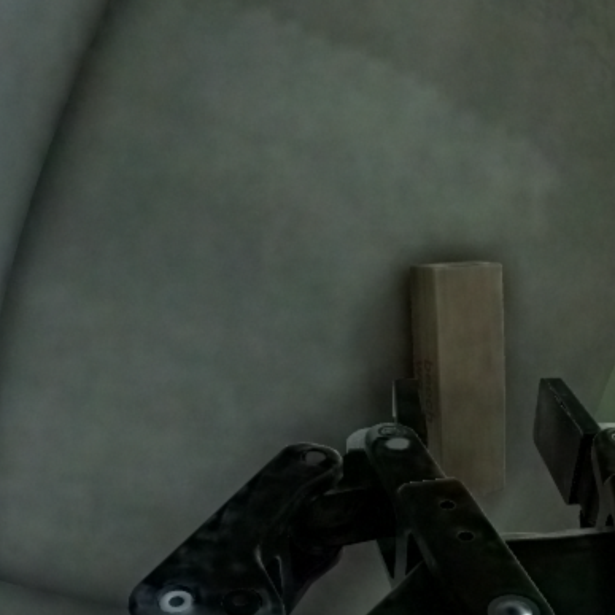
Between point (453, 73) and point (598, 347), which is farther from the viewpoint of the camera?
point (598, 347)

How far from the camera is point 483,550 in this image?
0.253ft

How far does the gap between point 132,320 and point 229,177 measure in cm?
4.6

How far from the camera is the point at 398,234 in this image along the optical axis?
0.171m

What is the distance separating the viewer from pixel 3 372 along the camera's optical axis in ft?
0.457

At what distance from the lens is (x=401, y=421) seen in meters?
0.134

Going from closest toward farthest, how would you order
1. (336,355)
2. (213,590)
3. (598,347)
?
(213,590)
(336,355)
(598,347)

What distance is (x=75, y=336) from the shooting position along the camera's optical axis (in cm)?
14.5

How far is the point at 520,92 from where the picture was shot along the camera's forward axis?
180 mm

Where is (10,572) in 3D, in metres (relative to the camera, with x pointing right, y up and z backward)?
(-0.090, -0.076, -0.142)

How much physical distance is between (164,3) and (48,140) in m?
0.049

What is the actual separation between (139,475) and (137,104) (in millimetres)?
101

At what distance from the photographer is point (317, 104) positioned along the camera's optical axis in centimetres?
15.9

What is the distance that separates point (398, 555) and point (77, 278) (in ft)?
0.340

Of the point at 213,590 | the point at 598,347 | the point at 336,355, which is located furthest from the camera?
the point at 598,347

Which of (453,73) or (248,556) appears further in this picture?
(453,73)

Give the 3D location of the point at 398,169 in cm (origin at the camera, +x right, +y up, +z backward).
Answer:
(2.7, 4.2, -16.9)

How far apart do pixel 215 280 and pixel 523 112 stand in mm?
119

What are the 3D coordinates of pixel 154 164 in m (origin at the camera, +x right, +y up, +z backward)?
(-0.041, 0.038, -0.147)

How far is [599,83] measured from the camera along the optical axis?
191 millimetres

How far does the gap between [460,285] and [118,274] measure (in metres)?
0.096

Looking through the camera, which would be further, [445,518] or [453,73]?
[453,73]

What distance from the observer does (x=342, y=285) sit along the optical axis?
167 mm
